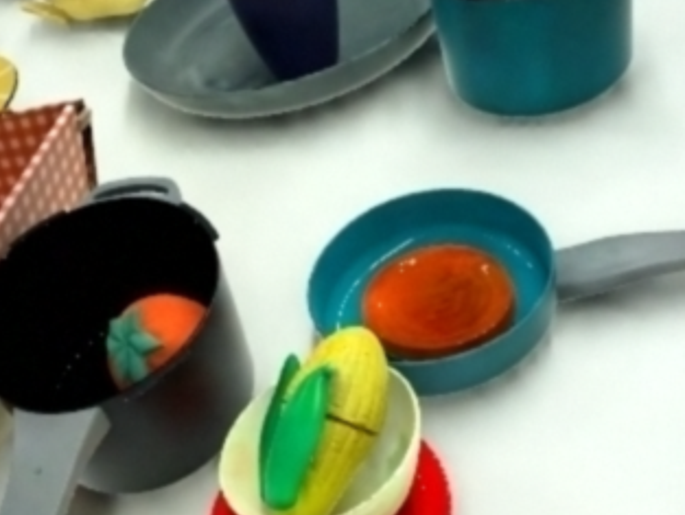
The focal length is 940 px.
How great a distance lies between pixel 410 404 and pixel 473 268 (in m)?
0.11

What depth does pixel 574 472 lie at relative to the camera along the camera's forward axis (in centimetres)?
37.4

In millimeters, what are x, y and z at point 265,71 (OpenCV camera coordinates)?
(-55, -132, 660)

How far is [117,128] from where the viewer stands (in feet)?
2.19

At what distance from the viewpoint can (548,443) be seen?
0.39 meters

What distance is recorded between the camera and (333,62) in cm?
63.5

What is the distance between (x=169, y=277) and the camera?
46.4 centimetres

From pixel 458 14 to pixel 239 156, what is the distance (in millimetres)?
169

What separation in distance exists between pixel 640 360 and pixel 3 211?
0.29 m

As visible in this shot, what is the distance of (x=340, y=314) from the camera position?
0.47 m

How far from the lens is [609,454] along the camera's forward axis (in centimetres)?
37.6

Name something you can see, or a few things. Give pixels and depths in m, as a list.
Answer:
- small teal frying pan (375, 226): 0.482 m
- black pot (167, 417): 0.378 m
- teal pot (502, 71): 0.524 m

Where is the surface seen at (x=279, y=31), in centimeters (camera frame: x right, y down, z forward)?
(-4.1, -14.4, 59.6)

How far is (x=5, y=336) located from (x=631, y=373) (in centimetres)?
27.4

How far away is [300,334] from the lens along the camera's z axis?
46.6 centimetres
